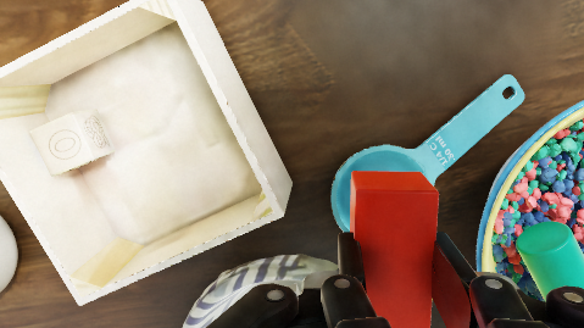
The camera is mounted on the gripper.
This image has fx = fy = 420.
Query: do i go right to grab the turquoise scoop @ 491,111? (yes/no)
Result: Yes.
Query: In the tool frame, what's the up/down move from the current aim to the turquoise scoop? Measure in cm.
Result: Up: 4.4 centimetres.
Query: Should the arm shift up or down, in the image from its camera, to be aimed at the wooden box @ 182,126?
Result: Up.
Query: Is the wooden box @ 182,126 beyond where the jaws end up after a 8.4 centimetres advance along their pointing direction? (yes/no)
Result: Yes.
Query: Operator question: is the wooden box @ 182,126 to the gripper's left in this view? (yes/no)
Result: Yes.
Query: depth of the turquoise scoop
Measure in cm.
Result: 26.2 centimetres.
